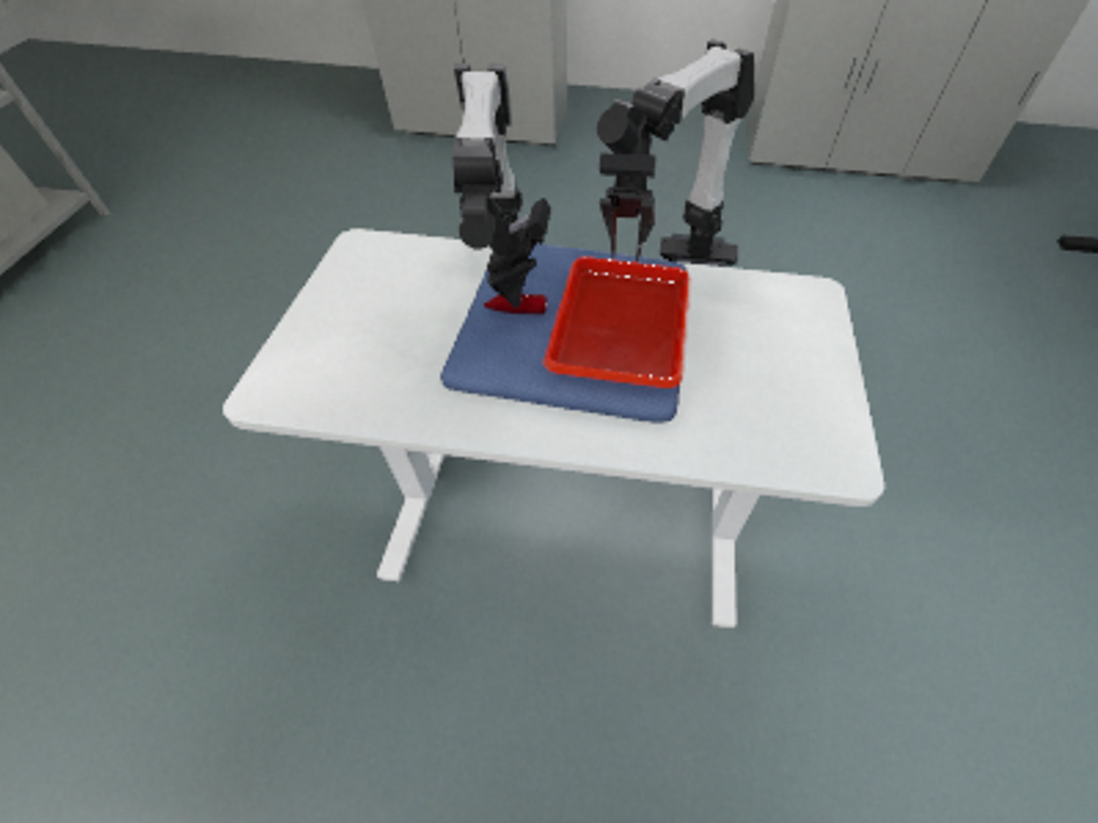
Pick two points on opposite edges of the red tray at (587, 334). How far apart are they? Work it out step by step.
Actual size ≈ 26.2 cm
Edge pixels: (555, 312), (687, 330)
Size in pixels = sqrt((687 - 555)^2 + (330 - 312)^2) = 133 px
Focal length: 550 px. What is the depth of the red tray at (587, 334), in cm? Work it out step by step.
Distance from the camera = focal length * actual size / size in pixels = 550 * 26.2 / 133 = 108.3 cm
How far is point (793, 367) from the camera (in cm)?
112.0
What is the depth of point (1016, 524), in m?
1.766
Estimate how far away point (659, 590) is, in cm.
160.6
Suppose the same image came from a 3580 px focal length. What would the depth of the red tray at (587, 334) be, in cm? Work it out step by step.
Distance from the camera = focal length * actual size / size in pixels = 3580 * 26.2 / 133 = 705.2 cm
